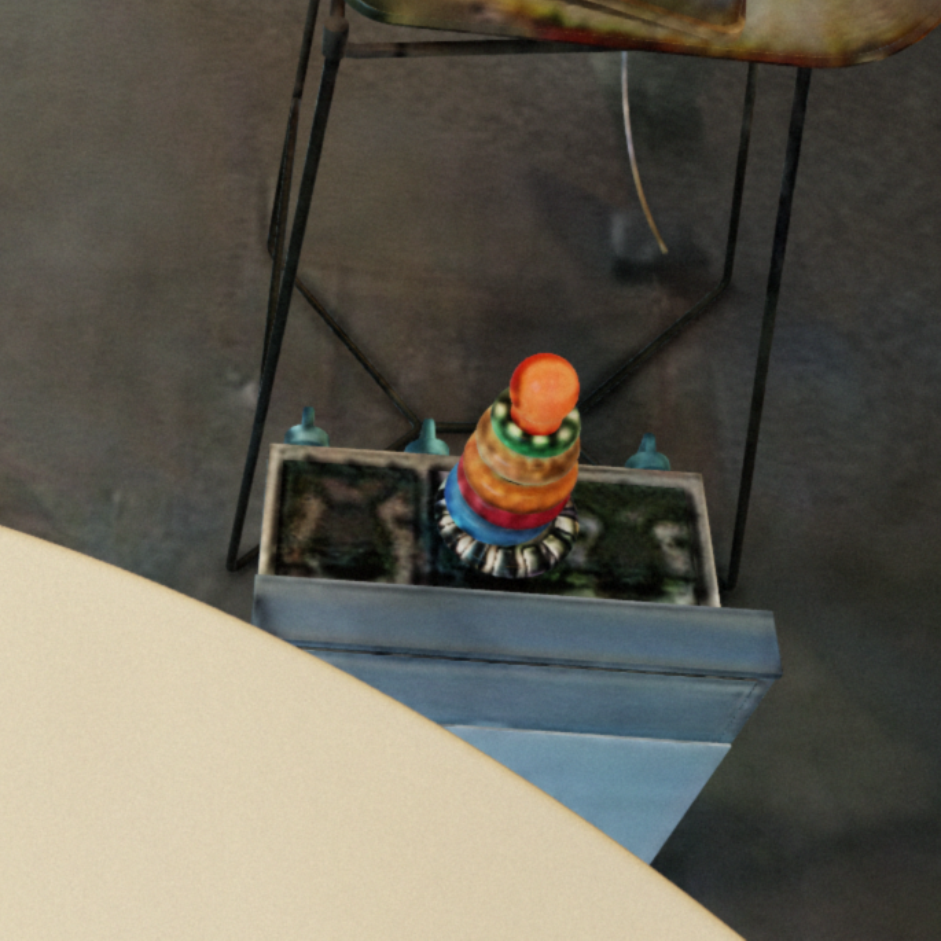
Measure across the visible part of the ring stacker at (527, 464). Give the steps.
Physical span: about 9.3 cm
Opposite edges: (456, 463), (578, 466)
Span in the image = sqrt((578 - 456)^2 + (466 - 463)^2) = 122 px
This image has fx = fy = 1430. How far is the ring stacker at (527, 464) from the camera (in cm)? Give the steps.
Distance from the camera = focal length * physical span / span in the image = 1430 * 9.3 / 122 = 109.0 cm
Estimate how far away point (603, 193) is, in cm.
193.9
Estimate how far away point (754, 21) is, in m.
0.997
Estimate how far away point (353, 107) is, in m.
2.018
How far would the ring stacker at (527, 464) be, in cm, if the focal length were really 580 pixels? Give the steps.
Distance from the camera = focal length * physical span / span in the image = 580 * 9.3 / 122 = 44.2 cm
